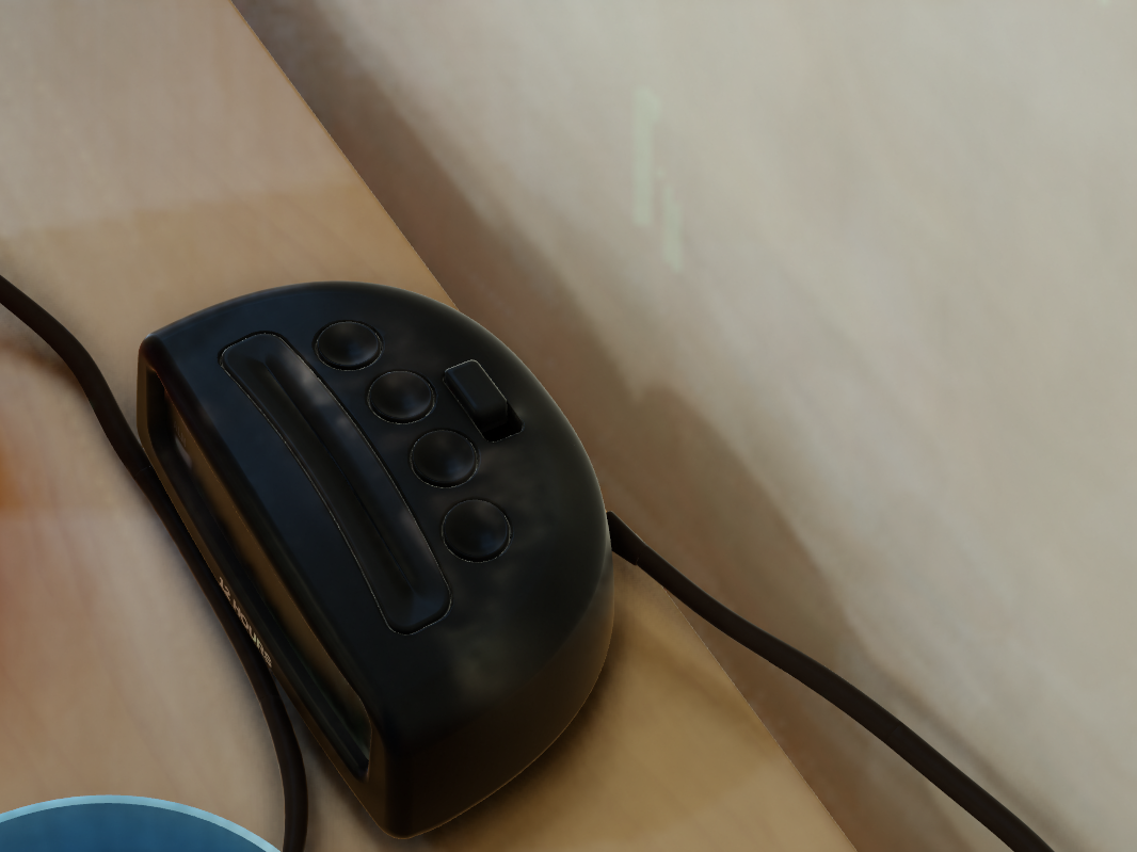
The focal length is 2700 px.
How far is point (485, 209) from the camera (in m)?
0.563
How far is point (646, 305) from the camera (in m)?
0.503
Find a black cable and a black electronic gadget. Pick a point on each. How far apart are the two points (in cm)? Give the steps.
Black cable: at (240, 645), depth: about 48.0 cm
Black electronic gadget: at (345, 478), depth: about 45.8 cm
Offset across the image: about 3.6 cm
Depth offset = 48.0 - 45.8 = 2.2 cm
Distance = sqrt(offset across the image^2 + depth offset^2) = sqrt(3.6^2 + 2.2^2) = 4.2 cm
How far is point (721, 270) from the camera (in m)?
0.463
